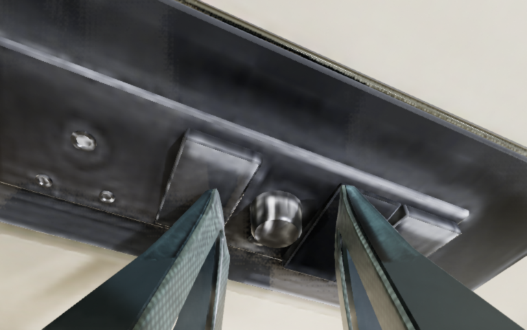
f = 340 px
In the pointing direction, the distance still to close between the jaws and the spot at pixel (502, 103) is 2 centimetres.
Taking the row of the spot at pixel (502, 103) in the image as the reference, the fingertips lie below it.
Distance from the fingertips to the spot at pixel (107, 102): 5 centimetres.
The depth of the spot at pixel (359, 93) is 9 centimetres.
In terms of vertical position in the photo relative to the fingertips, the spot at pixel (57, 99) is further up.
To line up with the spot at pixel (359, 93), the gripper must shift right.
